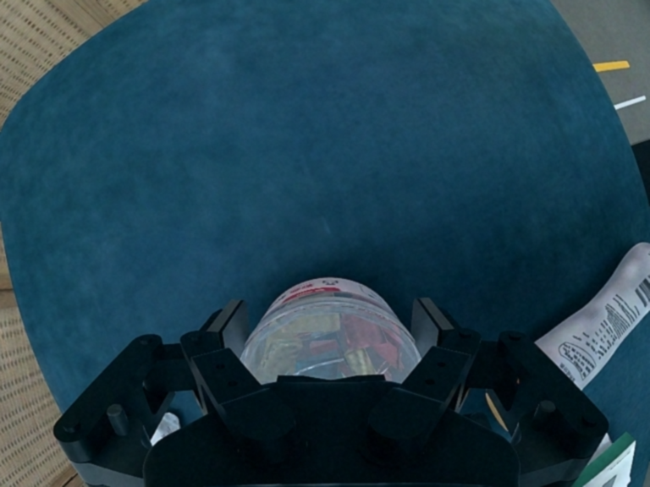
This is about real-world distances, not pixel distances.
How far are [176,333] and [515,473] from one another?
0.756 feet

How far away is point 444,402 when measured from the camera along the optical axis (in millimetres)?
59

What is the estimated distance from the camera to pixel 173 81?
0.214 metres

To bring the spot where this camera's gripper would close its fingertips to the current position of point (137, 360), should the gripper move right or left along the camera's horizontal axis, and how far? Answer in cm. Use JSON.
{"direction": "left", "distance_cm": 6.3}

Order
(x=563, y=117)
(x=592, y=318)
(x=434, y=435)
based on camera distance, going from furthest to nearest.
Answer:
(x=563, y=117)
(x=592, y=318)
(x=434, y=435)

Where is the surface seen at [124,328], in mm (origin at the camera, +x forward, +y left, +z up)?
(212, 167, -71)

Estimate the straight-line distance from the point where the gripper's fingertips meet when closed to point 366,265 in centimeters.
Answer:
7.1

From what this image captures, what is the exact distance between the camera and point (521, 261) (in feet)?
0.692

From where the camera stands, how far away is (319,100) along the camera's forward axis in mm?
213

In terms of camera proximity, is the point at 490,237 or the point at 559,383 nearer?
the point at 559,383

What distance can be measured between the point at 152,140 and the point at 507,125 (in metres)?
0.293

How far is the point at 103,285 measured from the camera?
0.697 feet

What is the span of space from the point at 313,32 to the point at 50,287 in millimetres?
338

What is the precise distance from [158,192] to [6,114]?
84.3 centimetres

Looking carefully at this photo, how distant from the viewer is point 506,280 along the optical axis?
21.1cm

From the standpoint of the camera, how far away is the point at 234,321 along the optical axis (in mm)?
124

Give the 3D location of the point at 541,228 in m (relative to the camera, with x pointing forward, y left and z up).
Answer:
(0.211, -0.179, 0.012)

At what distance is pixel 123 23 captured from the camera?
0.215m

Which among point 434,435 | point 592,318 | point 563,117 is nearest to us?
point 434,435

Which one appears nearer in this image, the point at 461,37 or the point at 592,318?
the point at 592,318

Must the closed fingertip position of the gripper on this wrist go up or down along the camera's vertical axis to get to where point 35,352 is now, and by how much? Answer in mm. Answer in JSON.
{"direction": "down", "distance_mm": 84}

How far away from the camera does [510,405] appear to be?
0.268 feet

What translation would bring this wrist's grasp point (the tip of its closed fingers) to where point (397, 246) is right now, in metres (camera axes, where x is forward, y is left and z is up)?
(0.063, -0.048, 0.033)

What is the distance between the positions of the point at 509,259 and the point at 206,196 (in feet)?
0.776

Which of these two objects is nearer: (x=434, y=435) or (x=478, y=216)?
(x=434, y=435)

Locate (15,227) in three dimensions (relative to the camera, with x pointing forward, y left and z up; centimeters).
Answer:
(21.4, 33.8, 1.7)

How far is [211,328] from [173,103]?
0.198 meters
